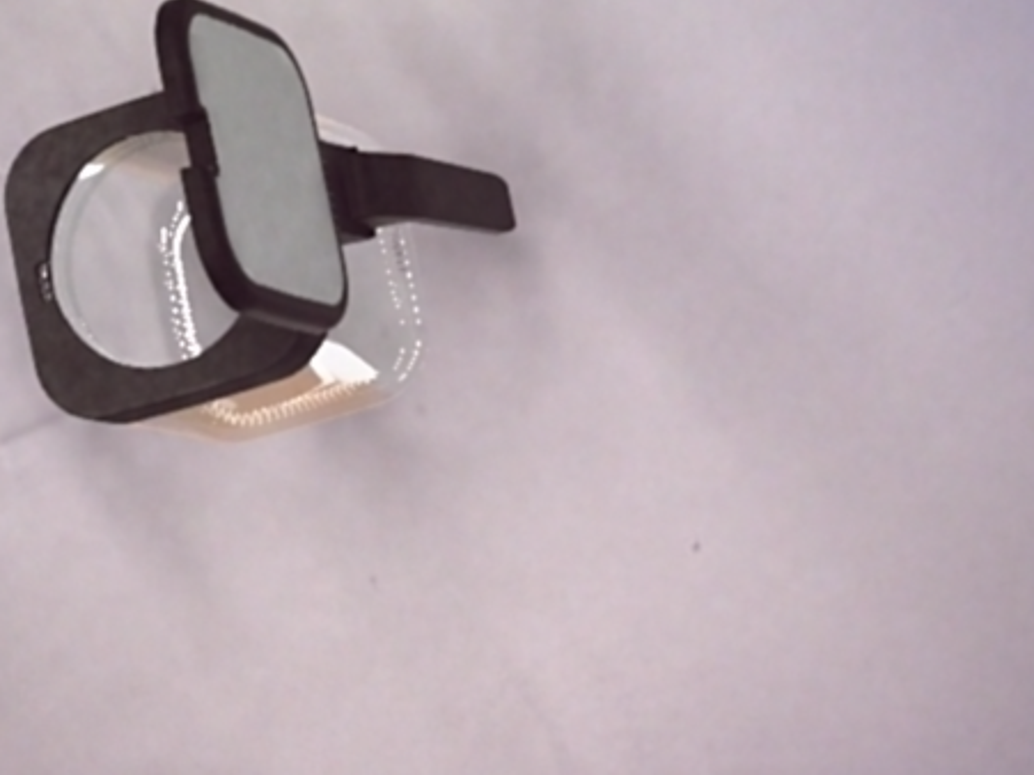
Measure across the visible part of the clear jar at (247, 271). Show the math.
Physical span ~ 11.3 cm
Edges: (37, 135), (412, 378)
Apparent span = sqrt((412 - 37)**2 + (378 - 135)**2) = 447 px
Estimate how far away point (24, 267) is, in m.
1.040
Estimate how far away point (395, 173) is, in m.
1.011
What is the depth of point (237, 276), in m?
0.931
